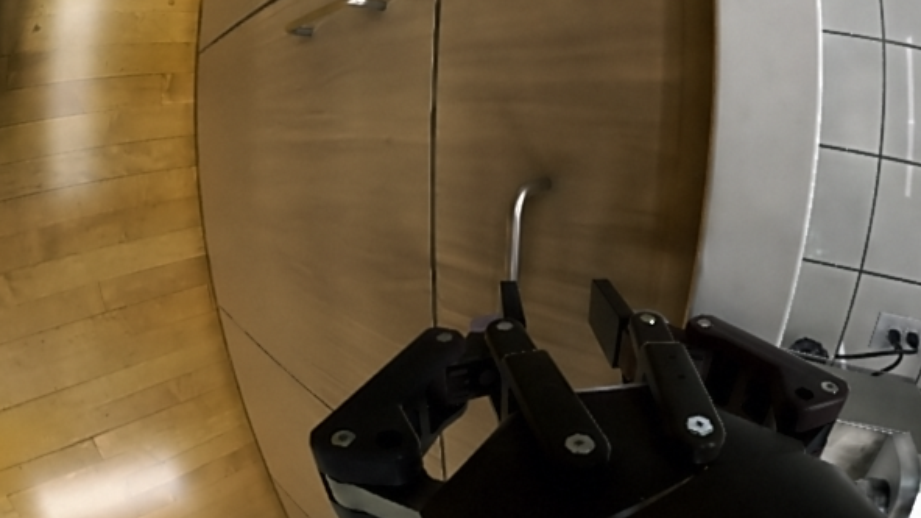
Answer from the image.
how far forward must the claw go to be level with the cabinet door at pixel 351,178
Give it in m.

0.147

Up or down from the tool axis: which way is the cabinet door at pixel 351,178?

up

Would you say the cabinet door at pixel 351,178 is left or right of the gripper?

left

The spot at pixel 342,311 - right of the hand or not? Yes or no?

No

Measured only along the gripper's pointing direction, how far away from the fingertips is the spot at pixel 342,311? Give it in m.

0.163

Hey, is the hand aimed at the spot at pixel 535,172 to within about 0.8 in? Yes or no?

No

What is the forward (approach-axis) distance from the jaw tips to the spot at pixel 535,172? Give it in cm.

4.9

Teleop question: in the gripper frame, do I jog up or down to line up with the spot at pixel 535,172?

up

